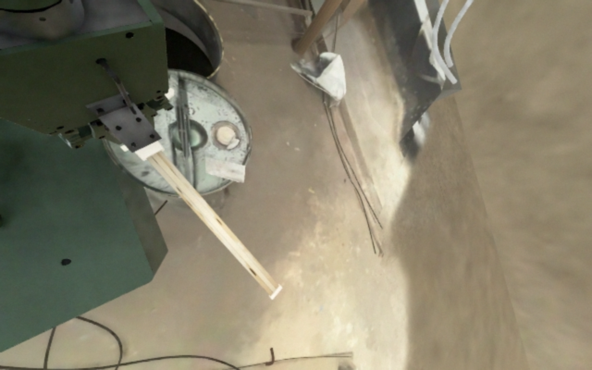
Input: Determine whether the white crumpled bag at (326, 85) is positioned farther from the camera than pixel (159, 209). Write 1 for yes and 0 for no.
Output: 1
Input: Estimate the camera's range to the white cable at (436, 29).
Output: 28.3 inches
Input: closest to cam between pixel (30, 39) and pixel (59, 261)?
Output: pixel (30, 39)
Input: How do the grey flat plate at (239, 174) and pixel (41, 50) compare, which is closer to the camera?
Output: pixel (41, 50)
